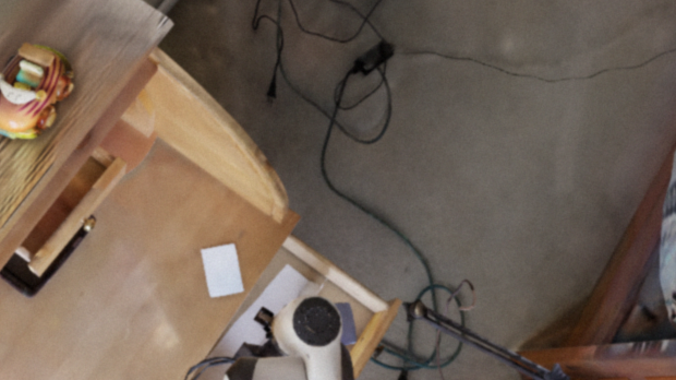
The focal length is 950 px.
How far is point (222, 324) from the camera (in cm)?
165.3
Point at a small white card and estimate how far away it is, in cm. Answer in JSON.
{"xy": [220, 257], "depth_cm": 168.1}
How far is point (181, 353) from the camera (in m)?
1.63
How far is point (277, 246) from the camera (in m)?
1.71
